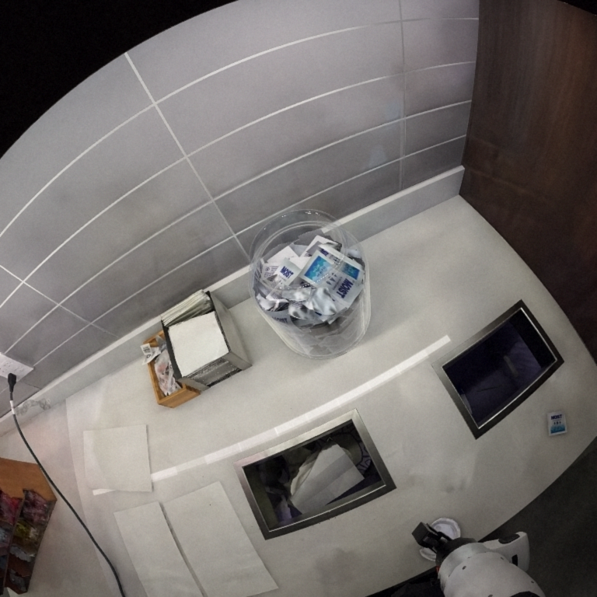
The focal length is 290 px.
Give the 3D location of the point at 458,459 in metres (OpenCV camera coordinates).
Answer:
(0.311, 0.313, 0.456)

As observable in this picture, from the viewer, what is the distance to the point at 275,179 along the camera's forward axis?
503 millimetres

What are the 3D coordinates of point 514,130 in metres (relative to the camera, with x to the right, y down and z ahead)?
(0.450, -0.350, 0.428)

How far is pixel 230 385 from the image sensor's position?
2.107ft

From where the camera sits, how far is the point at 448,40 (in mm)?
347

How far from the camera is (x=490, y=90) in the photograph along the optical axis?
1.372 feet

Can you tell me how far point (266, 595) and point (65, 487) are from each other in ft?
2.29

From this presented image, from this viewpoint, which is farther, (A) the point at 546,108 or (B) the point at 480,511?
(B) the point at 480,511

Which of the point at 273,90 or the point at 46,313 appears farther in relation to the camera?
the point at 46,313

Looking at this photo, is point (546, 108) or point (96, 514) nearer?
point (546, 108)

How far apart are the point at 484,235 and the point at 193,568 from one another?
1097 millimetres

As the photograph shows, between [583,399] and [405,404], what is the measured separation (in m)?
0.45

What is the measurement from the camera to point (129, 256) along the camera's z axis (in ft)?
1.61

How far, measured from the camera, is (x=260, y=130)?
41.2 centimetres

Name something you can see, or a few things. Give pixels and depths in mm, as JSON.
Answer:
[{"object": "white paper sheet", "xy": [129, 459], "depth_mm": 600}, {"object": "metal napkin holder", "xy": [239, 357], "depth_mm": 589}, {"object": "white folded paper", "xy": [320, 484], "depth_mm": 604}]

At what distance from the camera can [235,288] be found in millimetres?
682

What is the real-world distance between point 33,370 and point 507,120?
1341 mm

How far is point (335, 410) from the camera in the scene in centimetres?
56.5
